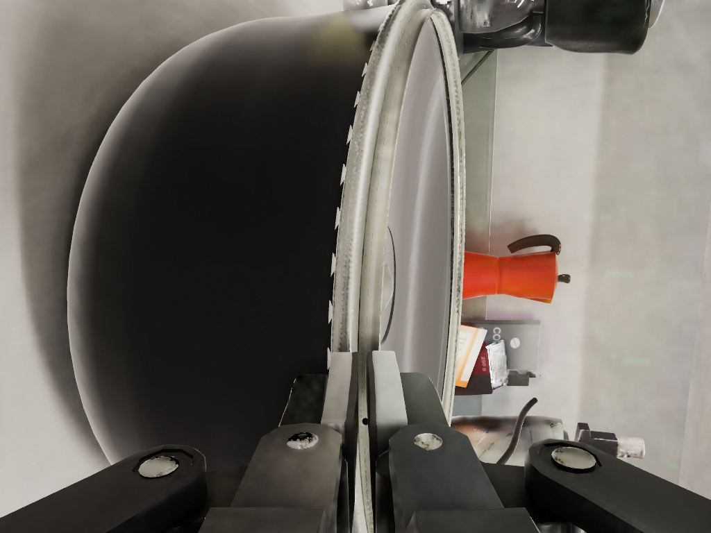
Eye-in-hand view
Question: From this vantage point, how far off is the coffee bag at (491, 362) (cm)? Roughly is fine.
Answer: Close to 107 cm.

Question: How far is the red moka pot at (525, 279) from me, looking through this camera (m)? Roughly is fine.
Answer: Roughly 0.95 m.

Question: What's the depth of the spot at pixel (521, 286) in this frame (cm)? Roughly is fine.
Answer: 96 cm, roughly.

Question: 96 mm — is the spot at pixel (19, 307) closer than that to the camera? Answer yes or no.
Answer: no

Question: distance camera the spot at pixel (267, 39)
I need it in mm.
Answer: I'd estimate 173 mm.

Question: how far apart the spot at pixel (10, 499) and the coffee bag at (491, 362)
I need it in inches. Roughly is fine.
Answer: About 39 in, straight-line.

